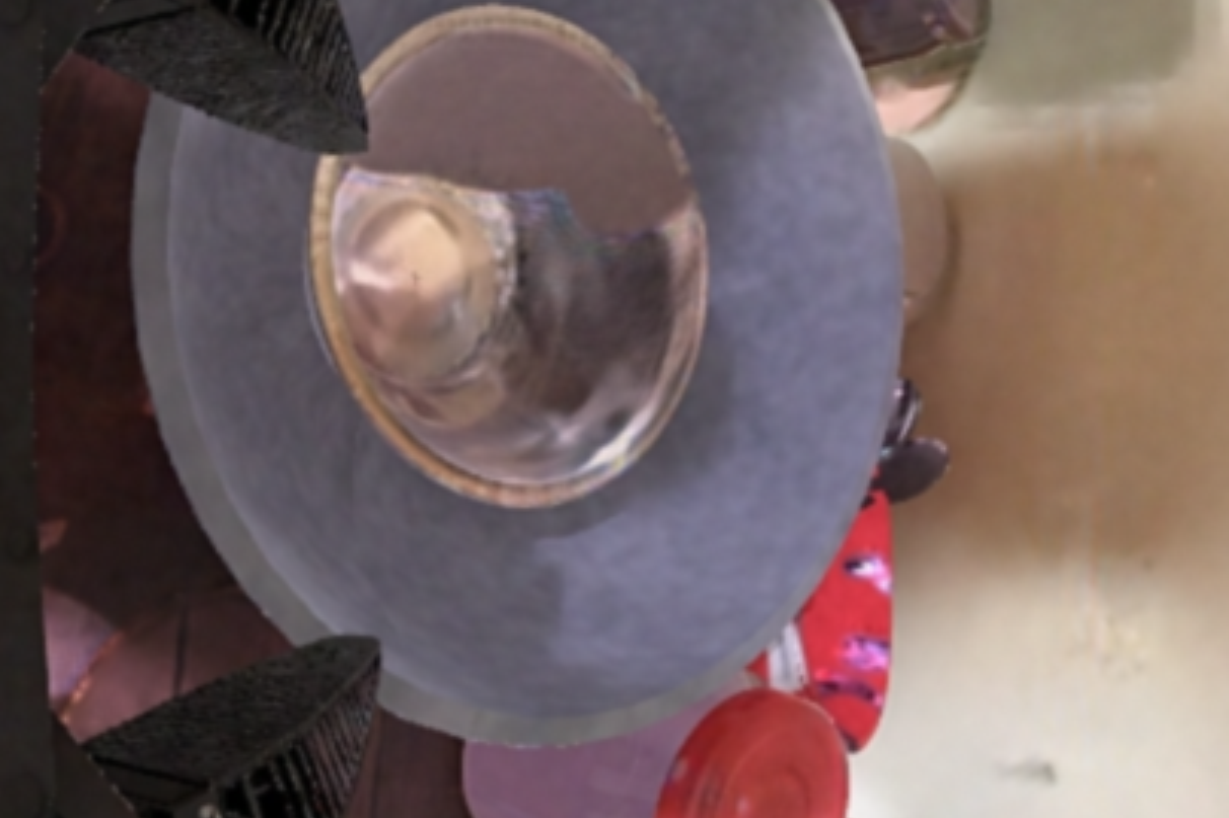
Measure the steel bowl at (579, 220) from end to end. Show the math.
Physical size ≈ 17.8 cm
Edges: (506, 6), (506, 507)
Size in pixels = 507 - 6 = 501 px
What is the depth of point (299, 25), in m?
0.141
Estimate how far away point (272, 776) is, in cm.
11.8
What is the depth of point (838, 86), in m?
0.416
